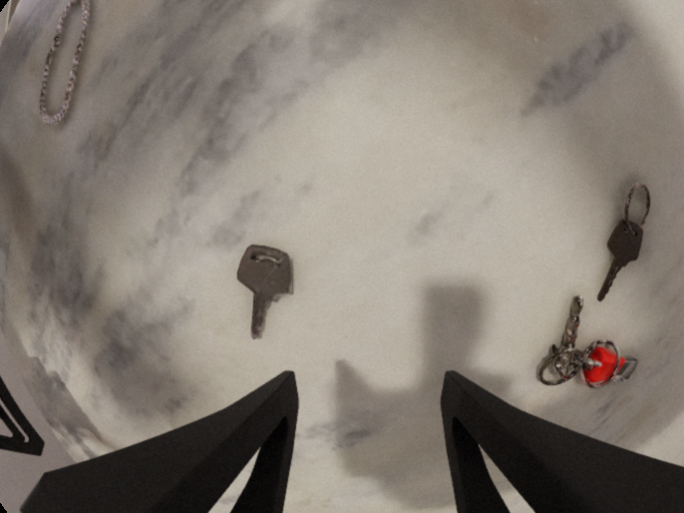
Q1. how far is the loose grey key near (267, 286) off the gripper centerline, left or right? A rough figure will do.
A1. 4cm left

Q2. how much to move the arm left or right and up or down so it lines up with the silver chain bracelet
A rough figure will do.
A2. 16cm left, 13cm up

Q3. What's the vertical misalignment between the gripper heading and the split key ring near (621, 239), seen in the wrist cam? A rough figure will do.
A3. 4cm up

